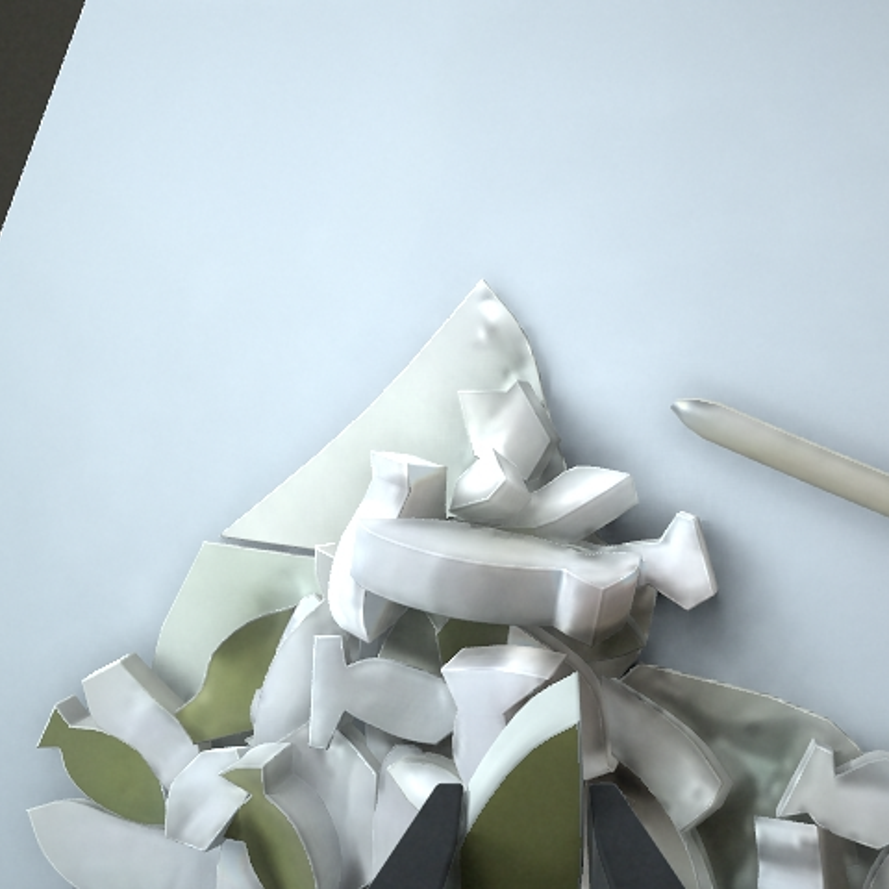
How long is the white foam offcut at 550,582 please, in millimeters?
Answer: 59
